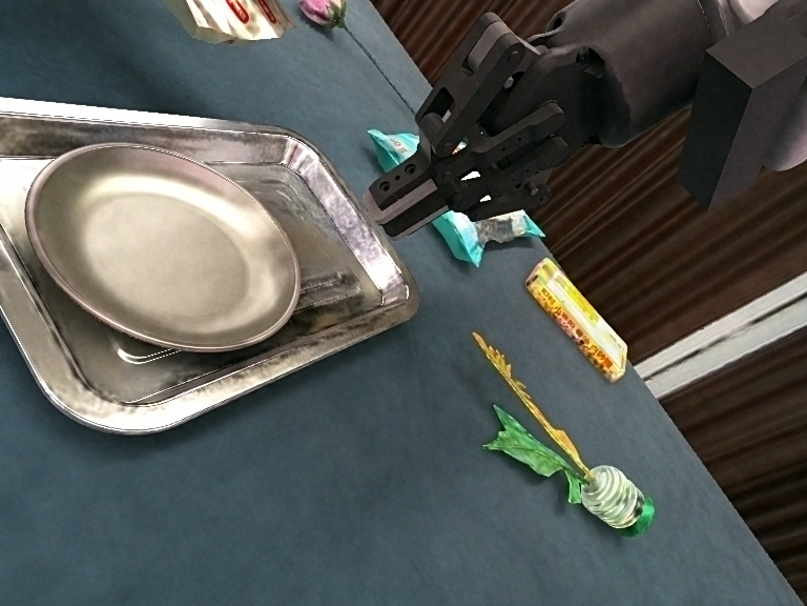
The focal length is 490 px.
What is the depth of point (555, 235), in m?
0.75
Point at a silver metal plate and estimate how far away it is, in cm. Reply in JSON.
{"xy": [221, 268], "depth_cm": 28.0}
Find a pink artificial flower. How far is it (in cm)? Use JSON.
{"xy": [330, 17], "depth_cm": 58.2}
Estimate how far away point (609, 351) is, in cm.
54.7
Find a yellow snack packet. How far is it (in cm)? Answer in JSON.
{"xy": [571, 312], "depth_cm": 54.2}
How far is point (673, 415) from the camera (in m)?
0.68
